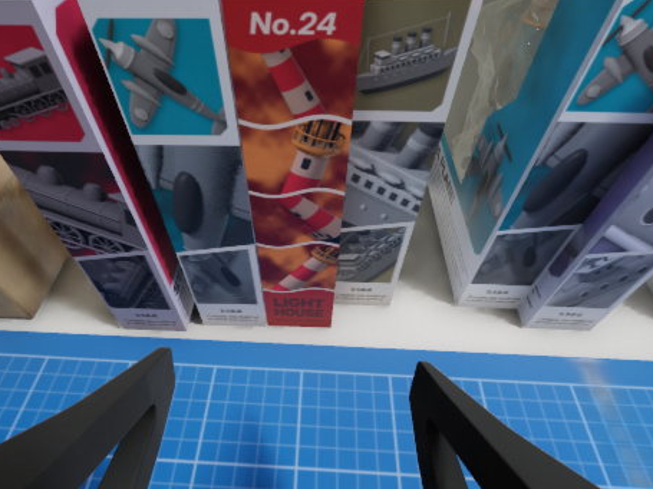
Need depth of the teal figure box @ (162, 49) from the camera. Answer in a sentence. The depth is 117 millimetres.
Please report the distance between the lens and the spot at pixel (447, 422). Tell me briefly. Somewhere near 86 millimetres.
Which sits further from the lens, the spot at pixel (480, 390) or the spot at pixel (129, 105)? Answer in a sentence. The spot at pixel (480, 390) is the more distant one.
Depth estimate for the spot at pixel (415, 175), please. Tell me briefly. Around 177 millimetres.
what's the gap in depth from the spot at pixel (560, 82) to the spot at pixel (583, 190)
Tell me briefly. Around 26 millimetres deeper.
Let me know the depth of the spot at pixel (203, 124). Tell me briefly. Somewhere near 136 millimetres.
